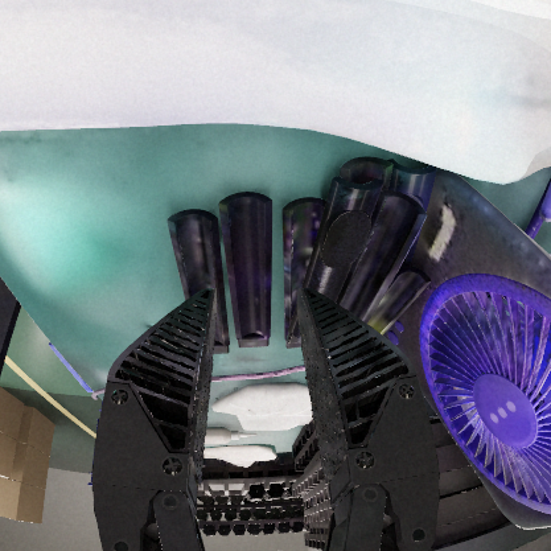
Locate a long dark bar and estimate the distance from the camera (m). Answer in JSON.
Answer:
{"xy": [253, 280], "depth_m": 0.206}

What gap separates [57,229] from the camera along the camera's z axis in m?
0.170

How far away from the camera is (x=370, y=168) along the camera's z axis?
15.2 centimetres

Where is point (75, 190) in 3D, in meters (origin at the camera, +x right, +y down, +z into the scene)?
(-0.087, -0.036, 0.152)

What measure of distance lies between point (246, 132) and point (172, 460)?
114 mm

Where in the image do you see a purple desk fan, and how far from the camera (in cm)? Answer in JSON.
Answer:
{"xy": [518, 410], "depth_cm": 14.9}

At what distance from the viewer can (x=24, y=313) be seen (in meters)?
1.573

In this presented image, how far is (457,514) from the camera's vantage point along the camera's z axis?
22.4cm

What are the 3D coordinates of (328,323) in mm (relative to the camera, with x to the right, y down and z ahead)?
(17, 15, 125)

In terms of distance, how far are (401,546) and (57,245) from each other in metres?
0.193

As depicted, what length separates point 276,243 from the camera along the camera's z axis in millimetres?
192

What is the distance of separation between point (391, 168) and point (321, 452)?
0.357 feet

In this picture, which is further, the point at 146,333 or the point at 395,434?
the point at 146,333

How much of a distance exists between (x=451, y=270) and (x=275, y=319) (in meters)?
0.118

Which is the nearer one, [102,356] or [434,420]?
[102,356]

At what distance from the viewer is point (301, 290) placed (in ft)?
0.464

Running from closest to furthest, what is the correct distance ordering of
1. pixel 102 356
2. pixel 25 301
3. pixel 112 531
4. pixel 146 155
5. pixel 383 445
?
pixel 112 531 < pixel 383 445 < pixel 146 155 < pixel 25 301 < pixel 102 356

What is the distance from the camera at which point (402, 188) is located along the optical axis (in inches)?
6.13

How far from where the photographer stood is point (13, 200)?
15.1 cm
